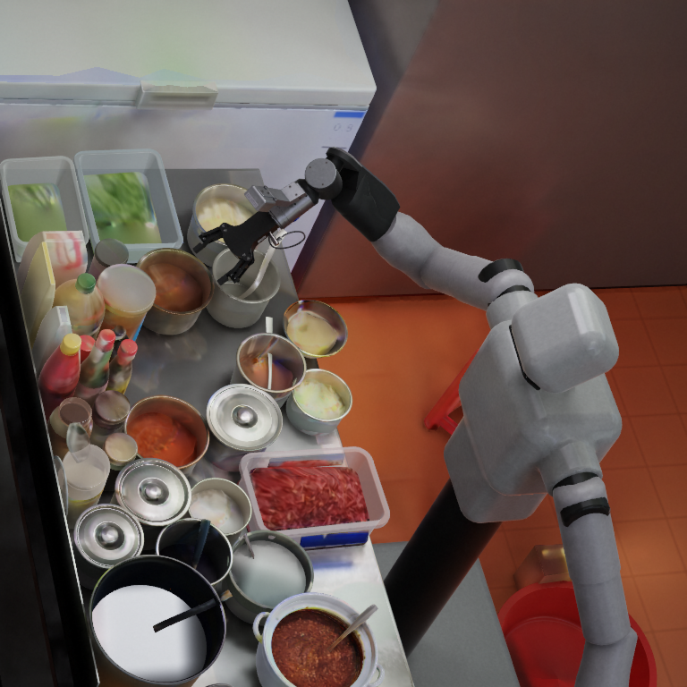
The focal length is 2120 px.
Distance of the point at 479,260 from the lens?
around 12.8 feet
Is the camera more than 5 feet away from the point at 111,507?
yes
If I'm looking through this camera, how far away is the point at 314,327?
around 13.6 feet
